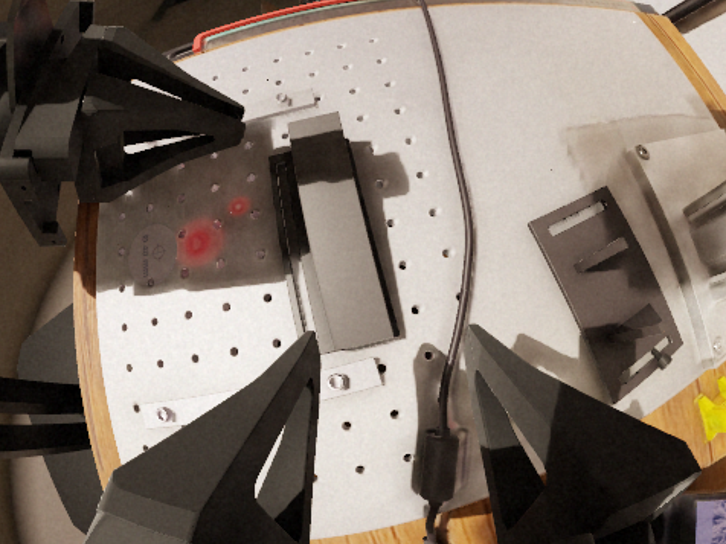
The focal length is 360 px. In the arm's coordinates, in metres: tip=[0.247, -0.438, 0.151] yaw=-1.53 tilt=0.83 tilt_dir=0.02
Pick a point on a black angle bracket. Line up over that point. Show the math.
Black angle bracket: at (327, 215)
Spot straight below the gripper: (389, 351)
Offset right in the picture ≈ -0.028 m
Offset up in the picture ≈ 0.066 m
Picture right, in the arm's axes = (cos(yaw), sin(yaw)) = (cos(-1.53), sin(-1.53)) = (0.041, -0.999)
Picture up, in the arm's axes = (-sin(yaw), cos(yaw)) = (0.999, 0.041)
Move = offset right × picture right + offset up × picture up = -0.028 × (0.041, -0.999) + 0.066 × (0.999, 0.041) = (0.065, 0.031) m
Target = tip + move = (0.247, -0.438) + (0.065, 0.031) = (0.312, -0.407) m
Distance to move = √(0.065² + 0.031²) = 0.072 m
Lined up already (within 0.02 m)? 0.072 ≥ 0.02, so no
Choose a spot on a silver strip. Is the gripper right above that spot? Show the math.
Silver strip: at (299, 101)
Spot straight below the gripper: (389, 351)
Offset right in the picture ≈ -0.053 m
Offset up in the picture ≈ 0.157 m
Picture right, in the arm's axes = (cos(yaw), sin(yaw)) = (cos(-1.53), sin(-1.53)) = (0.041, -0.999)
Picture up, in the arm's axes = (-sin(yaw), cos(yaw)) = (0.999, 0.041)
Move = offset right × picture right + offset up × picture up = -0.053 × (0.041, -0.999) + 0.157 × (0.999, 0.041) = (0.155, 0.059) m
Target = tip + move = (0.247, -0.438) + (0.155, 0.059) = (0.402, -0.379) m
Distance to move = √(0.155² + 0.059²) = 0.166 m
Lined up (within 0.02 m)? 0.166 ≥ 0.02, so no
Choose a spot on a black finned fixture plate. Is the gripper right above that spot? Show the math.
Black finned fixture plate: at (623, 276)
Spot straight below the gripper: (389, 351)
Offset right in the picture ≈ 0.145 m
Offset up in the picture ≈ 0.028 m
Picture right, in the arm's axes = (cos(yaw), sin(yaw)) = (cos(-1.53), sin(-1.53)) = (0.041, -0.999)
Picture up, in the arm's axes = (-sin(yaw), cos(yaw)) = (0.999, 0.041)
Move = offset right × picture right + offset up × picture up = 0.145 × (0.041, -0.999) + 0.028 × (0.999, 0.041) = (0.034, -0.144) m
Target = tip + move = (0.247, -0.438) + (0.034, -0.144) = (0.281, -0.582) m
Distance to move = √(0.034² + (-0.144)²) = 0.148 m
Lined up (within 0.02 m)? 0.148 ≥ 0.02, so no
